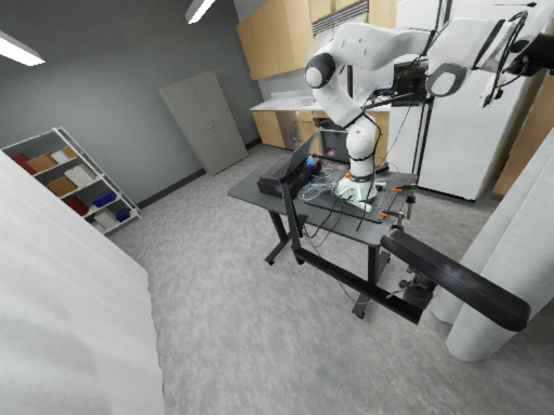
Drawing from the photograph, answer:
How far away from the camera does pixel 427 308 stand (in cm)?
138.6

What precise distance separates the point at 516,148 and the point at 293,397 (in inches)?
96.58

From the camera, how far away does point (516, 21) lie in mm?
1150

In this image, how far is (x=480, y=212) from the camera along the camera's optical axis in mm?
1829

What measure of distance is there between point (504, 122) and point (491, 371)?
63.91 inches

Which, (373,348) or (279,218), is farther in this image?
(279,218)

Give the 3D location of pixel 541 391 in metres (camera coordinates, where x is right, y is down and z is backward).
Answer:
(1.334, 0.930, -0.986)

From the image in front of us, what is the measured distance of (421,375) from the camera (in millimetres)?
1149

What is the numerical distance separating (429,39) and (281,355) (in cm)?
184.3

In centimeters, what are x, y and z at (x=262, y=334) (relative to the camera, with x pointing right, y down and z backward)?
(-11.8, 102.5, -157.7)

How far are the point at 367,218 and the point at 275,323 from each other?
47.17 inches

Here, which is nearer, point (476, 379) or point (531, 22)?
point (531, 22)

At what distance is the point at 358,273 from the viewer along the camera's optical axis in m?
1.724

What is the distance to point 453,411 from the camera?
1019mm

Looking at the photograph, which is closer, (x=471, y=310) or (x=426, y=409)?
(x=471, y=310)

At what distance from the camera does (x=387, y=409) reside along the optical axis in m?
1.090

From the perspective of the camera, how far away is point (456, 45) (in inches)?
18.81

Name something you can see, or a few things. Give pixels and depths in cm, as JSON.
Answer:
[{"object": "black box", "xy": [305, 174], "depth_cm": 131.9}, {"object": "laptop", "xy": [286, 162], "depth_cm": 142.2}]
